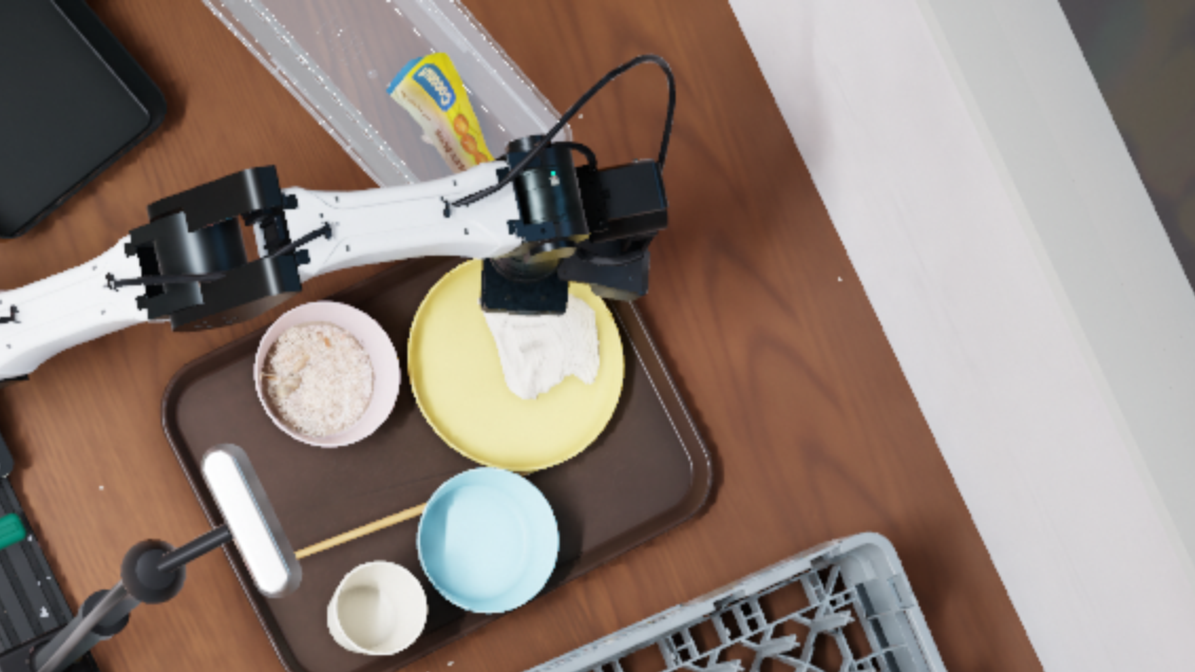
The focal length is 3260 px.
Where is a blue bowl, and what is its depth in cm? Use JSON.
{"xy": [486, 533], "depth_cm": 272.0}
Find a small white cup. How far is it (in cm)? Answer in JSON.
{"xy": [397, 609], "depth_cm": 267.7}
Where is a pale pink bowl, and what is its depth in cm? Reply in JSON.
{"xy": [376, 339], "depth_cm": 268.2}
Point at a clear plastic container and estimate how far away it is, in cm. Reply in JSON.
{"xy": [220, 7], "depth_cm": 271.2}
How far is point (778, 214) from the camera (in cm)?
284.5
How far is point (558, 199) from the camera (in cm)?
237.1
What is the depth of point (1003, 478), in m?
2.771
